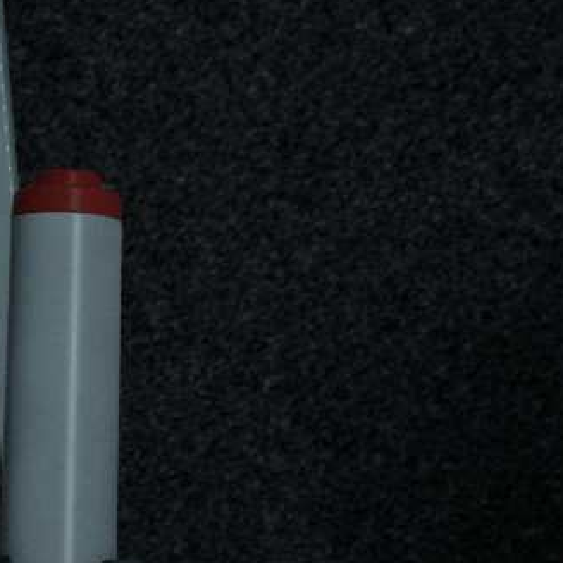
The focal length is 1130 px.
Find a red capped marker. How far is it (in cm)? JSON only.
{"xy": [78, 296], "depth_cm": 16.9}
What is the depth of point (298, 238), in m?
0.910
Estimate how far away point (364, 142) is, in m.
0.898
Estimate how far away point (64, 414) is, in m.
0.167
